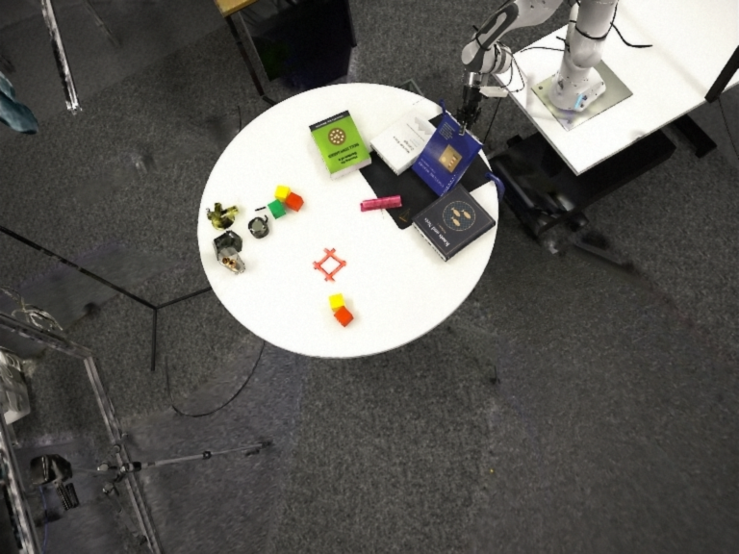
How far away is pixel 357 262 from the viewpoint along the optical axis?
231.7 centimetres

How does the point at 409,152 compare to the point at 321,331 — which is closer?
the point at 321,331

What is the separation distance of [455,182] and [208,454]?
1.461 metres

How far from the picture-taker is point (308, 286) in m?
2.305

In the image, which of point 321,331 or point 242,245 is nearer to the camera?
point 321,331

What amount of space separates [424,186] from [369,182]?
0.220 m

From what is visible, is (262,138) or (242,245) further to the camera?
(262,138)

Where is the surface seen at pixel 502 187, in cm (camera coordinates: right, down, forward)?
(51.5, -34.8, 234.7)

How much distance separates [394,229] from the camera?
2347mm

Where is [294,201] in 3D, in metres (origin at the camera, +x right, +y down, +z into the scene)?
(-0.292, -0.296, 2.381)

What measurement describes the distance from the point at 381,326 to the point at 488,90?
90.6 cm

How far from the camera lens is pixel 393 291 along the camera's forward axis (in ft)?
7.413

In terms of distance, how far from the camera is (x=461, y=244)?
224.4 cm

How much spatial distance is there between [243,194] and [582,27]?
1.392m

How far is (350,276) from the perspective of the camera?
2.300 meters

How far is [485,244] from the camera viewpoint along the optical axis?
2284mm

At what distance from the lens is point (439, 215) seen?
229.1cm
